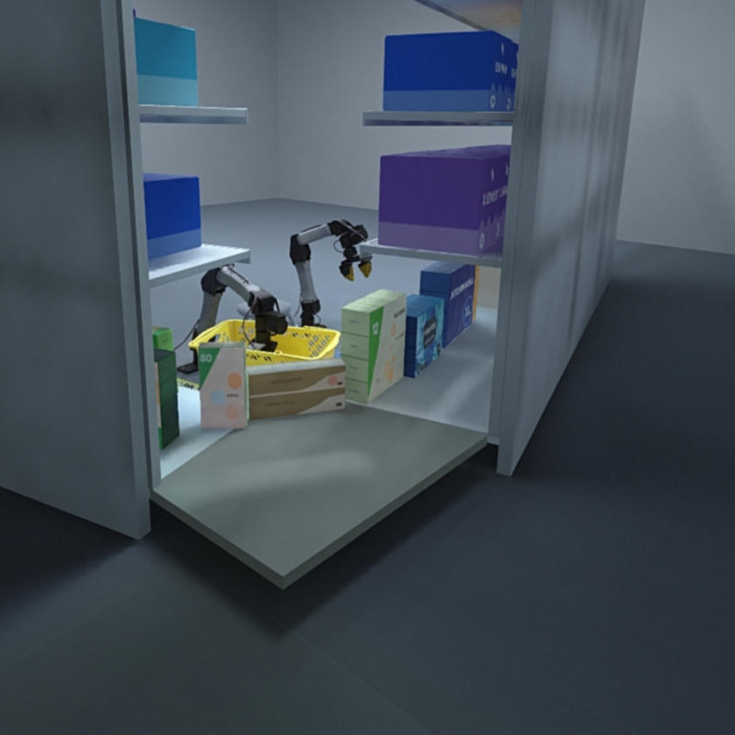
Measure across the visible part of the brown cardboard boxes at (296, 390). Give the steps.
Actual span ≈ 15.9 cm
Endpoints: (293, 361), (299, 414)
Span in pixels = √((299 - 293)² + (414 - 361)²) = 53 px
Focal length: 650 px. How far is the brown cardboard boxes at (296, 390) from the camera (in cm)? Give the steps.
Depth = focal length × actual span / span in pixels = 650 × 15.9 / 53 = 195.0 cm
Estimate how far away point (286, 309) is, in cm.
278.8
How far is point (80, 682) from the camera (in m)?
1.151
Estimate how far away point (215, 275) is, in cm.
241.0
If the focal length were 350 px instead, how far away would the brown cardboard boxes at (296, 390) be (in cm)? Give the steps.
Depth = focal length × actual span / span in pixels = 350 × 15.9 / 53 = 105.0 cm
